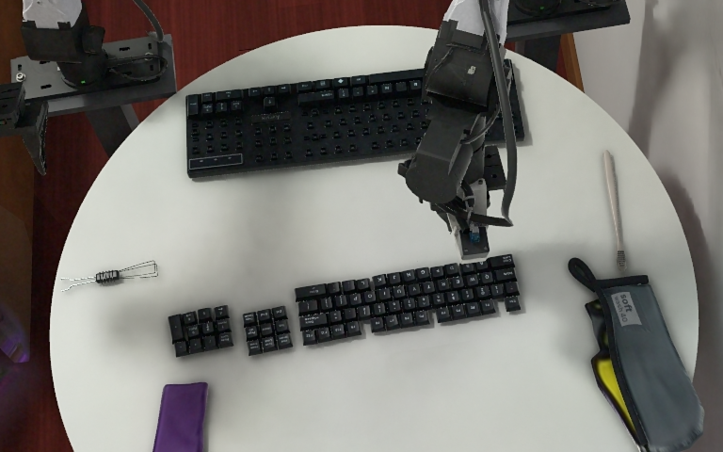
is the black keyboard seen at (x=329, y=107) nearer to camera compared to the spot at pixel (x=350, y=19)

yes

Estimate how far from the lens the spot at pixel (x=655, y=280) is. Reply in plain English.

I'd say 1.53 m.

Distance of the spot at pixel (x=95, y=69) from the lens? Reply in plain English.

Roughly 1.66 m from the viewpoint.

